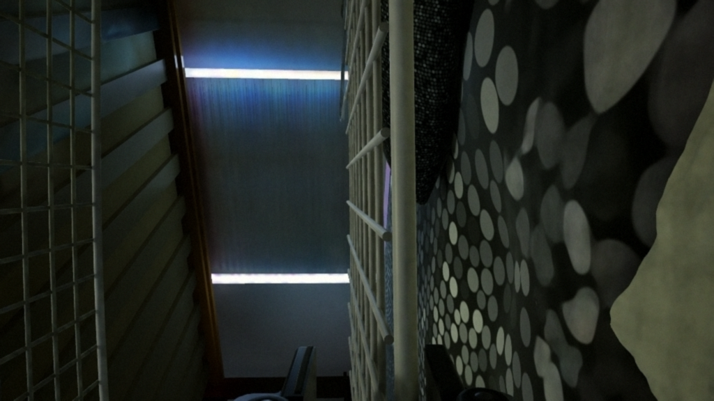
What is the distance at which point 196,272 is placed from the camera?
5.427 ft

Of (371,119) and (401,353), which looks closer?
(401,353)

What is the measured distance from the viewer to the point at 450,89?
623mm

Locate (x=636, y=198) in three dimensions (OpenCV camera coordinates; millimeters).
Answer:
(147, -1, 248)

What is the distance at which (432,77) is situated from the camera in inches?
23.66

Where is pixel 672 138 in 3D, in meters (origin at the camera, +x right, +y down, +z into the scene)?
(0.150, -0.030, 0.225)

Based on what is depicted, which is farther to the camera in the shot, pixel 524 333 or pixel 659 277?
pixel 524 333

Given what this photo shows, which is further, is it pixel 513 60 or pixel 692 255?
pixel 513 60

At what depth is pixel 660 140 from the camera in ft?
0.76

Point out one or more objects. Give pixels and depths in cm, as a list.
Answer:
- white wire shelf rack (401, 33): 11.9 cm

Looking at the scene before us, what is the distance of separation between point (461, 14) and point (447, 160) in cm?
22.7

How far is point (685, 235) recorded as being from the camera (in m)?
0.19

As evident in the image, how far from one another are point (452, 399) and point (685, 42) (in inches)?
8.29

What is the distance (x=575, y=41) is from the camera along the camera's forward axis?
0.32 metres

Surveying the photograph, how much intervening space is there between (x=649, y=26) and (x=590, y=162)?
84mm

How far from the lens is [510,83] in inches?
17.71

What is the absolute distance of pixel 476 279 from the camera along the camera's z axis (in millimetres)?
648

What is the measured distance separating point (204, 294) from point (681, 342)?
65.72 inches
